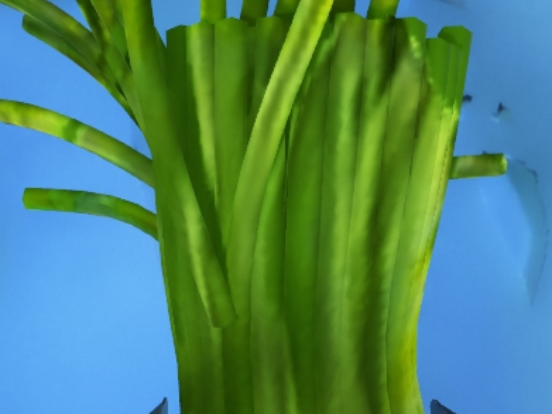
The camera is separated from the point at <225, 225> by 0.11m.
The depth of the point at <436, 293> is 0.26m.
The point at <84, 312> and the point at <225, 225> are 0.16m apart.
Relative to the camera, the point at <374, 191> sits at a depth of 0.12m.
The camera's distance to the point at <331, 26> comes out to 0.12m.
In this image, the depth of the point at <78, 221> is roughly 0.26m.
